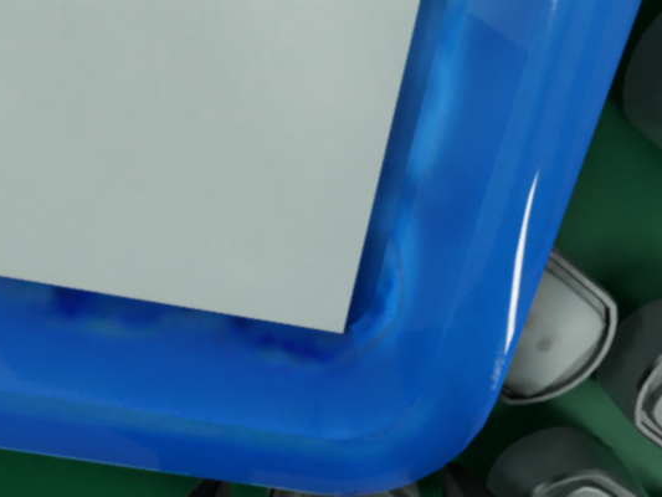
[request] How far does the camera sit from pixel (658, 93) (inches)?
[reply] 2.8 inches.
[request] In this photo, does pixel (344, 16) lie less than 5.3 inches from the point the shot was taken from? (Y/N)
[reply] Y.
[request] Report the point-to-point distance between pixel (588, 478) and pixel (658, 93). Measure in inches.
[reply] 2.6 inches.
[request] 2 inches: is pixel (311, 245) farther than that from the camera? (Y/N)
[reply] Y.
